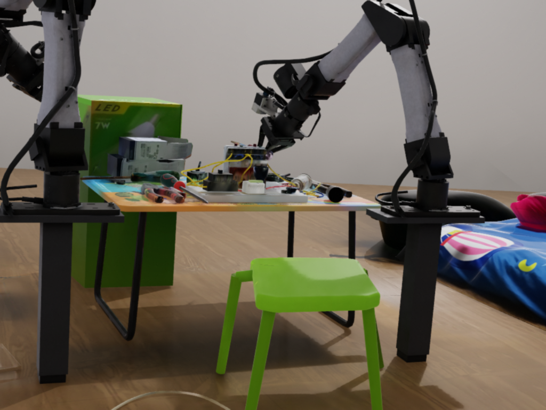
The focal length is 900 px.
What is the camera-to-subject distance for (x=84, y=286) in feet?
7.324

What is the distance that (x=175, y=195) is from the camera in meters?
1.858

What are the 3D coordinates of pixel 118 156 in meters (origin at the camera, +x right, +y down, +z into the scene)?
(-0.365, -0.115, 2.123)

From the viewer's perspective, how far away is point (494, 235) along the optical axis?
262.6 cm

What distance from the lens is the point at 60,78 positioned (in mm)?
1531

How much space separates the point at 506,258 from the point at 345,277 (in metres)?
0.914

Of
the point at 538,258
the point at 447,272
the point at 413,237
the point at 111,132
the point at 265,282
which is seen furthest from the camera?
the point at 447,272

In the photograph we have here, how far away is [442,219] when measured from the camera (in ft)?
5.927

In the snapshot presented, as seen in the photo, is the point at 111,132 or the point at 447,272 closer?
the point at 111,132

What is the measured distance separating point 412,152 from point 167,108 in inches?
27.44

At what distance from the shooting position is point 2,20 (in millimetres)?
1712

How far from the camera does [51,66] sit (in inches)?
60.35

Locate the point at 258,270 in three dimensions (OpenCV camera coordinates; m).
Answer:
(-0.026, 0.118, 1.629)

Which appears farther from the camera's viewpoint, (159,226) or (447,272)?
(447,272)

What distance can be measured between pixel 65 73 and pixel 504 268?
4.392ft

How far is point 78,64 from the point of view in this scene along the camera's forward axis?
153.1 centimetres

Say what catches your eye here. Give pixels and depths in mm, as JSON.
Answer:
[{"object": "green plastic stool", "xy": [350, 290], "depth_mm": 1537}]

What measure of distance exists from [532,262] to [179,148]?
0.950 metres
